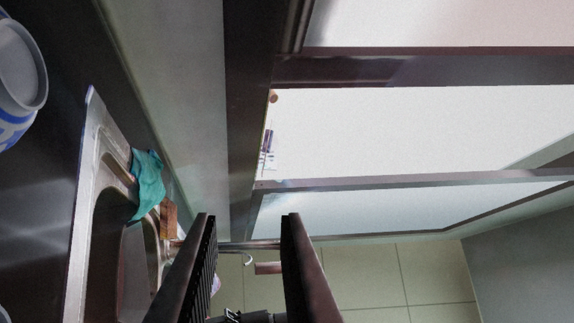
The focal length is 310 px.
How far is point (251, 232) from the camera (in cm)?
151.7
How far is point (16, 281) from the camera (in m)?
0.230
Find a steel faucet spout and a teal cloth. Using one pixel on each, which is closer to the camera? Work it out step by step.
Steel faucet spout: at (269, 244), depth ≈ 79.7 cm
Teal cloth: at (143, 160), depth ≈ 54.9 cm
Depths: 54.9 < 79.7
Answer: teal cloth
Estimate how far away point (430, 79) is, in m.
0.512
